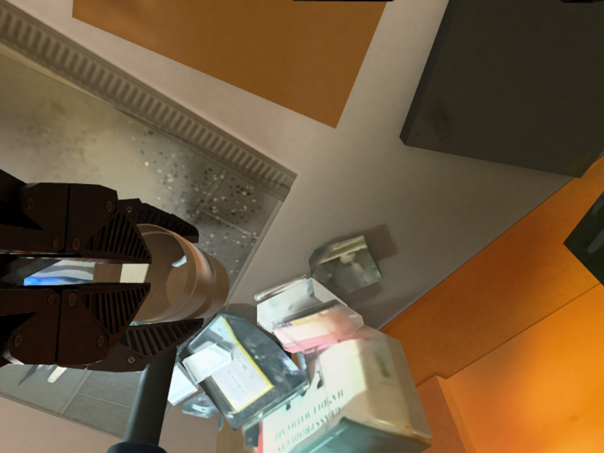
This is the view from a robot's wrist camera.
Q1. Aligning with the shiny gray block seen at (329, 261). Lateral correction? Vertical correction, in cm? Positive means right and down.
A1. (+12.0, -1.3)

Q2. In camera terms, does the TCP go up or down to point at the thin silvery rod seen at (277, 289)?
A2. down

Q3. Find the distance between the pink rectangular block seen at (296, 337) and the camera. (Unit: cm)
A3. 42.1

